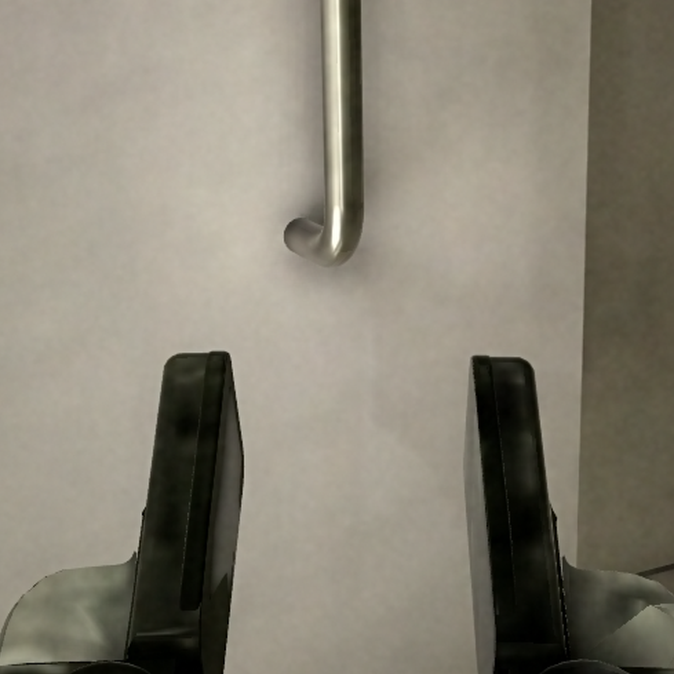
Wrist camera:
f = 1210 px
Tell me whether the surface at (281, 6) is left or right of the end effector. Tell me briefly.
Confirmed: left.

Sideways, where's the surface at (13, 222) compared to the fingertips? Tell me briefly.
Estimate: 69mm to the left.

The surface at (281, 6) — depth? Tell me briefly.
I'd estimate 254mm.

